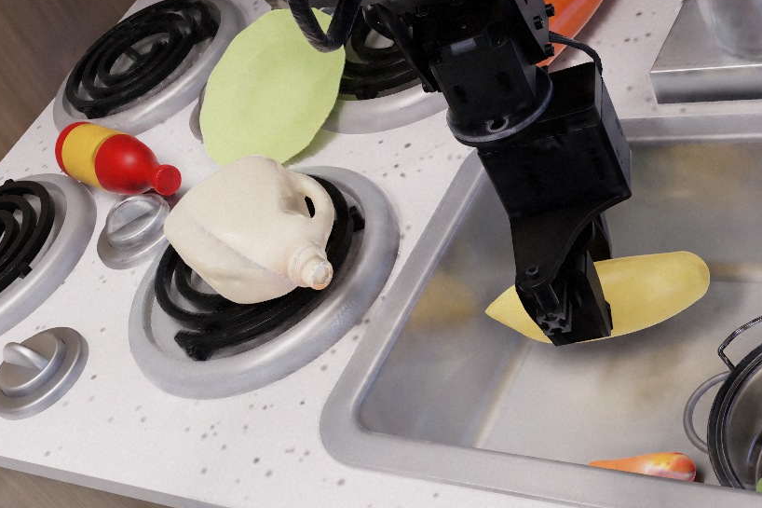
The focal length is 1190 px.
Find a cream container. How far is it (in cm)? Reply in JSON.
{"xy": [215, 225], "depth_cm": 50.8}
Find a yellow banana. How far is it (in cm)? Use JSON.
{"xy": [670, 281], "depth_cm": 47.5}
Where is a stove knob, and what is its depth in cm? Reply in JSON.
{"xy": [35, 354], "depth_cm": 56.8}
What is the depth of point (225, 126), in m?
0.65
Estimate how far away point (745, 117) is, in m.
0.48
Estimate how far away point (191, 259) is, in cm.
50.9
